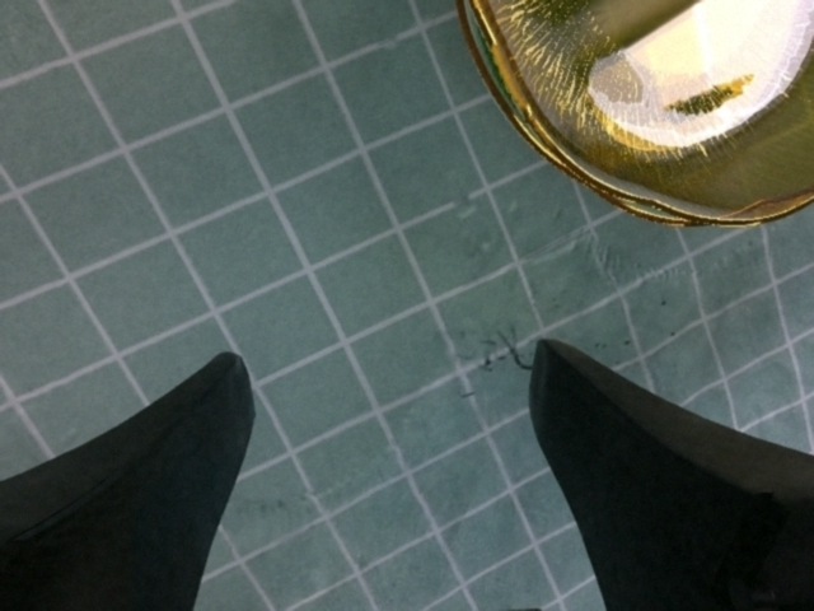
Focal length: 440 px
[request] What's the fingertip-to-target distance if the target is point [420, 503] (centimeters)? Format: JSON
[reply] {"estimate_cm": 14.5}
[request] How much lateral travel brings the tool tip in line with point [408, 498] (centimeters)? Format: JSON Positive means left.
[reply] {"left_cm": -0.6}
[request] For alignment with point [38, 106], is a left correction of the hand required? Format: JSON
[reply] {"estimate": true}
